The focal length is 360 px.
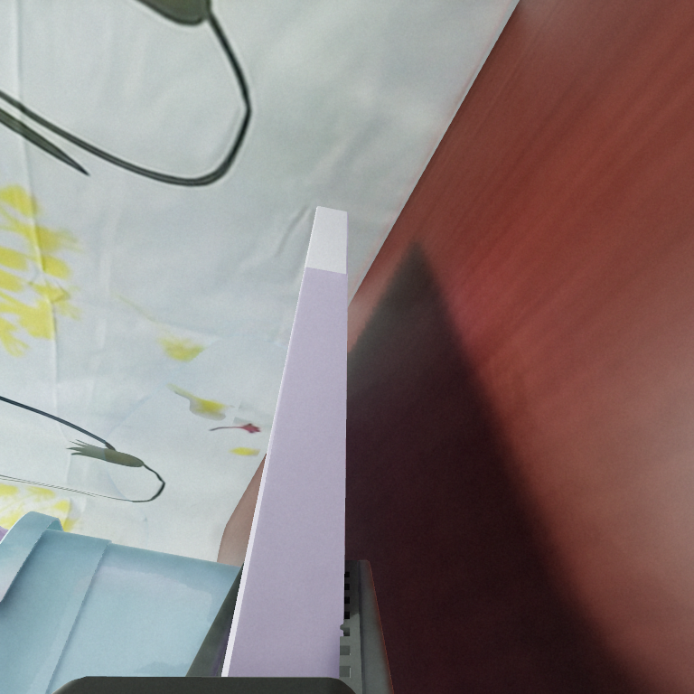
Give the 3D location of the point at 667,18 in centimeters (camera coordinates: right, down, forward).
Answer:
(11.7, -12.0, 13.0)

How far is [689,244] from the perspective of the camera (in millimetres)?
102

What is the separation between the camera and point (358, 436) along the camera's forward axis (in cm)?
27.0

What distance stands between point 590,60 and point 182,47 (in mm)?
240

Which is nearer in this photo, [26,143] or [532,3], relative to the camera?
[532,3]

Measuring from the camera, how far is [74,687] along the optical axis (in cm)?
2.5

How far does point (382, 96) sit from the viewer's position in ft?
0.859

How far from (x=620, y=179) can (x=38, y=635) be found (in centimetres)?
44.6

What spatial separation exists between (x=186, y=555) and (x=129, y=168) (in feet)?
2.324

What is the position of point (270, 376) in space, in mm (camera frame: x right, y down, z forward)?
(-98, 38, 458)

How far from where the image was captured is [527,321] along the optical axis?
150mm

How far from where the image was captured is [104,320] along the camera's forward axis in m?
0.382

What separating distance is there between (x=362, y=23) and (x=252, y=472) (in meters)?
0.593

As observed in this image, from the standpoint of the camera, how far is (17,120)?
0.251 meters

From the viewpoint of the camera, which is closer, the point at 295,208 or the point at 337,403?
the point at 337,403

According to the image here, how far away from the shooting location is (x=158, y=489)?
0.622 m

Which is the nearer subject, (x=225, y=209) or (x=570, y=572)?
(x=570, y=572)

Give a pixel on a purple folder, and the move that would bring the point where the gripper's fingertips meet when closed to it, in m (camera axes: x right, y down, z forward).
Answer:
[304,547], offset (0.001, -0.022, -0.012)
